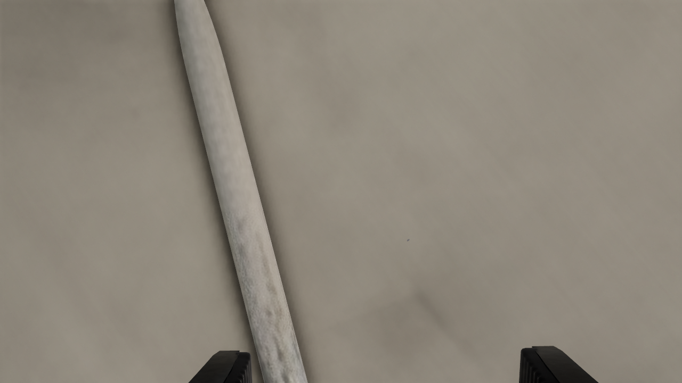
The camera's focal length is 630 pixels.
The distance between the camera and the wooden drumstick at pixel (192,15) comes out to 0.226 metres.
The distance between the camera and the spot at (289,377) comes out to 0.209 metres.
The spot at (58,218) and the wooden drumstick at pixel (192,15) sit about 0.090 metres from each other.
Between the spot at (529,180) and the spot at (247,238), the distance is 0.104 metres.
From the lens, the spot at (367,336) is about 0.224 metres away.
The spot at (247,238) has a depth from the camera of 0.215 metres.
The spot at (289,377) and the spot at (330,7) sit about 0.137 metres from each other.
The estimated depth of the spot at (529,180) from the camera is 0.229 metres.
